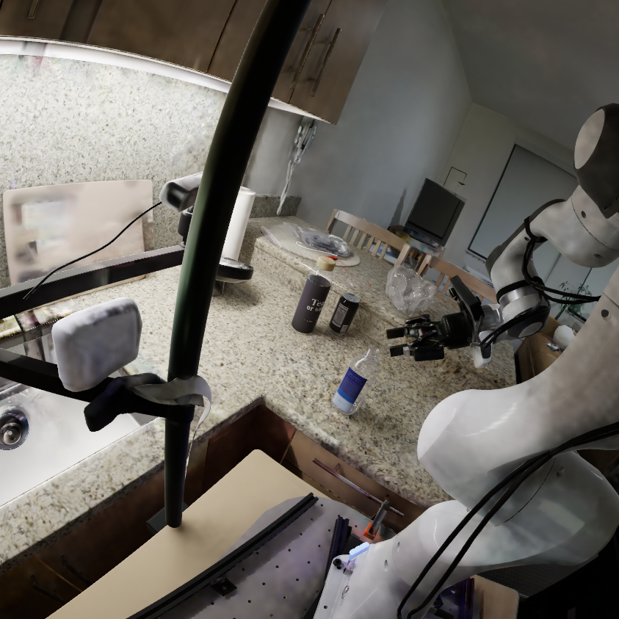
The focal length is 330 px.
So which is further, the chair located at (354,219) or the black can located at (344,316)? The chair.
How far back from the lens is the water bottle located at (364,366)? Give it in cm. Roughly is fine. Spell it out. Sixty-eight centimetres.
Is the white rounded box located at (84,347) set back farther from the camera than the point at (131,291)? Yes or no? No.
Distance of the point at (147,531) from camera < 28 centimetres? Yes or no? No.
Need depth of the point at (87,498) from the camera. Give it in cm. Roughly is fine. Spell it out. Thirty-seven centimetres.
Relative to the camera, is the point at (194,310) farther off than the point at (158,214)? Yes or no? No.
